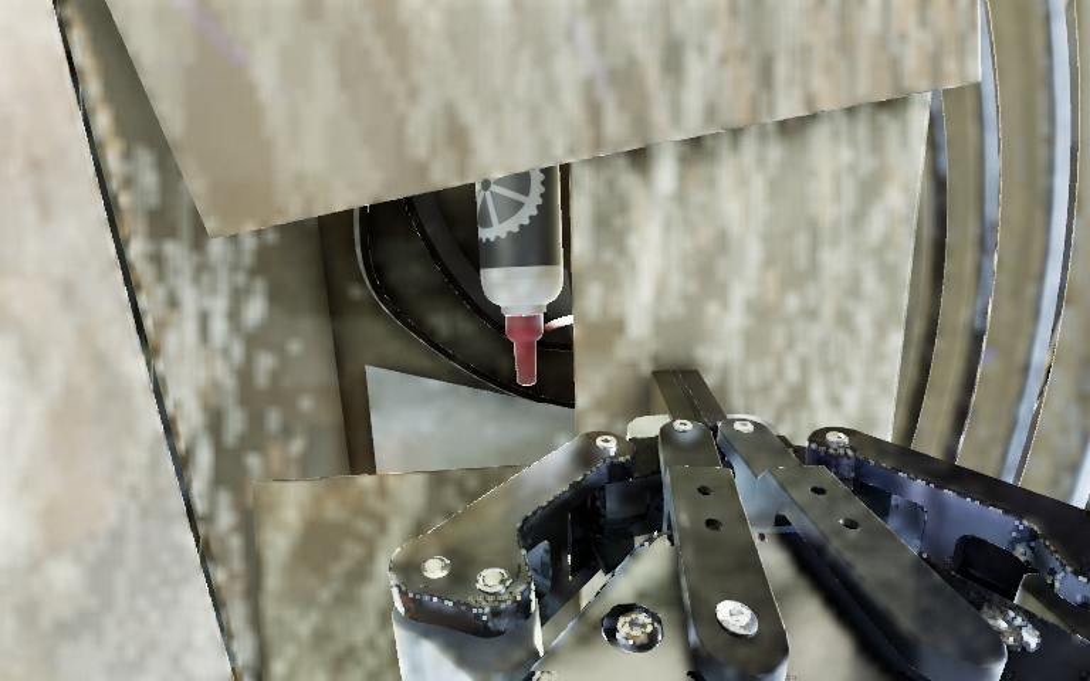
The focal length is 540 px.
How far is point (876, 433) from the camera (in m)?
0.19
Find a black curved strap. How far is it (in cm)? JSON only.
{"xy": [490, 311], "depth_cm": 26.3}
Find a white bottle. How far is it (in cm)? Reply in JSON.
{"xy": [515, 271], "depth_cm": 23.8}
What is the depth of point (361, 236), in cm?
24.4
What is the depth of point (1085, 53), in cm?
15.6
